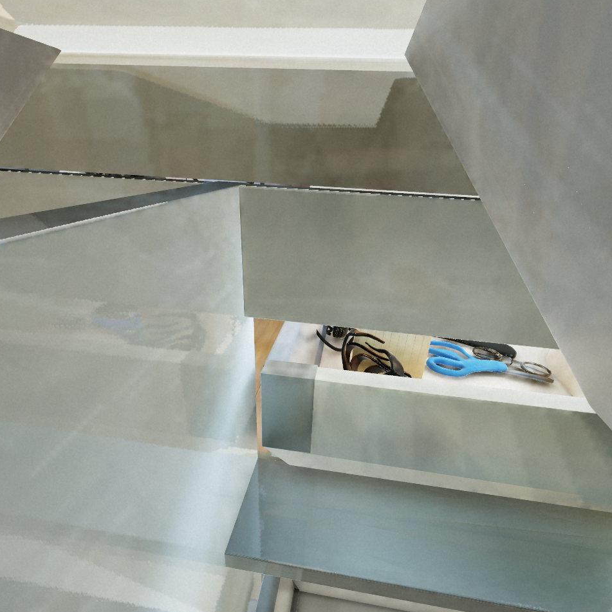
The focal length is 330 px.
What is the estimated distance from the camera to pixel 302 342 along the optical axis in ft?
1.00

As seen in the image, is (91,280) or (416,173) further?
(416,173)

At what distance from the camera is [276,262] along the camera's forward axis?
7.86 inches

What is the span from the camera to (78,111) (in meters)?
0.21

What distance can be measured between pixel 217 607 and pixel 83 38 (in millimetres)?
353

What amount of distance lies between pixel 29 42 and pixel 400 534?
0.36m

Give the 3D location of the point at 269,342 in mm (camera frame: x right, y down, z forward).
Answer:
(-170, 175, 1610)

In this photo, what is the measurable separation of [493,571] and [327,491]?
122mm

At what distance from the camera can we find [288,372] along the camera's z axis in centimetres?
23.4

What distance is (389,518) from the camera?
25.3 cm

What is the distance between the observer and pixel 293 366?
0.24 meters

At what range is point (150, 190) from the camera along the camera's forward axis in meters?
0.19

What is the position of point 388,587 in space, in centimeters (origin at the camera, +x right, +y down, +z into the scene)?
(5.4, 18.2, 21.7)

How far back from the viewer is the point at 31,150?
222mm

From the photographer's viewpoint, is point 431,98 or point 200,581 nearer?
point 431,98

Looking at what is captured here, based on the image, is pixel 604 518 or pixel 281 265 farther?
pixel 604 518

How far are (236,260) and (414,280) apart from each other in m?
0.10

